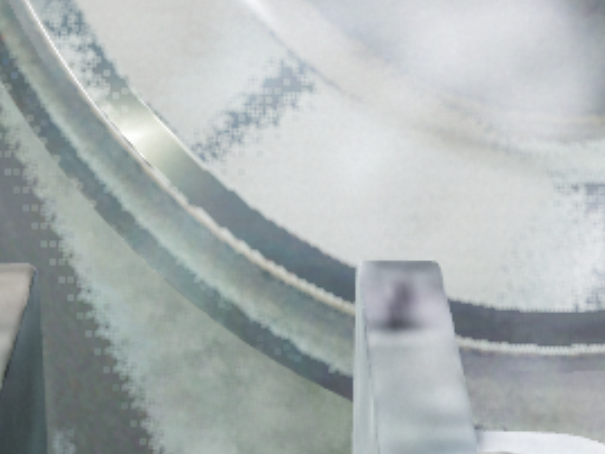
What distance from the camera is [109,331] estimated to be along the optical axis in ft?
0.901

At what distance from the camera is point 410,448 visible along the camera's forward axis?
5.05 inches

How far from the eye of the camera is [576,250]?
232 mm

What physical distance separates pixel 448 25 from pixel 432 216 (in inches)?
1.03

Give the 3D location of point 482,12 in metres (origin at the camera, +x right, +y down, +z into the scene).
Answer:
(0.024, -0.028, 0.246)

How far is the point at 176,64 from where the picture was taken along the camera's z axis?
0.263 metres

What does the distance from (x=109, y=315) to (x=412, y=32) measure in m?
0.062

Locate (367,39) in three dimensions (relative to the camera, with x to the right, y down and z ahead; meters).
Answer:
(0.009, -0.026, 0.258)

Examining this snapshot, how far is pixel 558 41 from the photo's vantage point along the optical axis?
240 mm

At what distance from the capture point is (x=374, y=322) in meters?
0.146

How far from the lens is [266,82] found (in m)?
0.261

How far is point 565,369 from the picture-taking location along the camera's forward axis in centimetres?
22.3

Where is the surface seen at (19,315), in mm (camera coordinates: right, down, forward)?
(-23, 7, 148)

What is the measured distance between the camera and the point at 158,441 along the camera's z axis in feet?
0.904
